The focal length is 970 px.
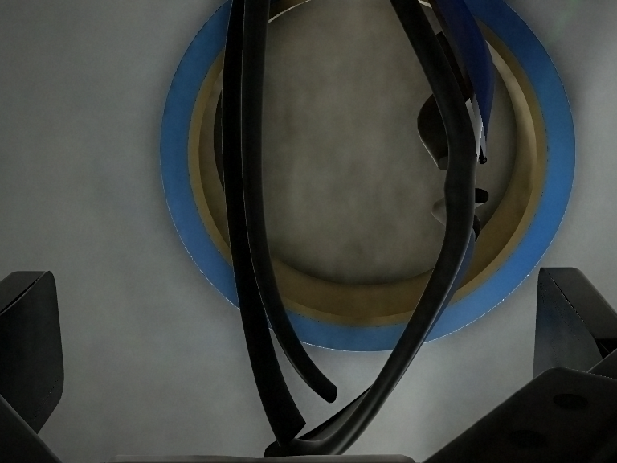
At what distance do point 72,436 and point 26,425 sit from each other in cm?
19.7

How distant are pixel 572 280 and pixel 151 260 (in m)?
0.142

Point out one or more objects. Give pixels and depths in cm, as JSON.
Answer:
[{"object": "glasses", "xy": [458, 94], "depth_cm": 18.0}]

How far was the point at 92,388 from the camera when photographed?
0.269m

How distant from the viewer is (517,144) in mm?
247

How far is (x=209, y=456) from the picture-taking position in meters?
0.094

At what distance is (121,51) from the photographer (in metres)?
0.247

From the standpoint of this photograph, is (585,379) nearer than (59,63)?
Yes

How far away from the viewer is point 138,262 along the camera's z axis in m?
0.260

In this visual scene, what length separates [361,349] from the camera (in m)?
0.234

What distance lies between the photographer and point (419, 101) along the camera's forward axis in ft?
0.810

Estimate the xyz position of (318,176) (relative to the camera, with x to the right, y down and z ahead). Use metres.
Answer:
(0.003, -0.014, 0.252)

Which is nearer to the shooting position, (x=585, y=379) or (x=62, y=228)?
(x=585, y=379)

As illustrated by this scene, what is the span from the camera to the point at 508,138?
0.814 ft

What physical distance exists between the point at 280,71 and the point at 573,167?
0.252 ft

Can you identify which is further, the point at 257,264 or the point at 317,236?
the point at 317,236

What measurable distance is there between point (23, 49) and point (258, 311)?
0.301 feet

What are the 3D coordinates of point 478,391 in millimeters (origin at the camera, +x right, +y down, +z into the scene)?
(47, 44, 265)
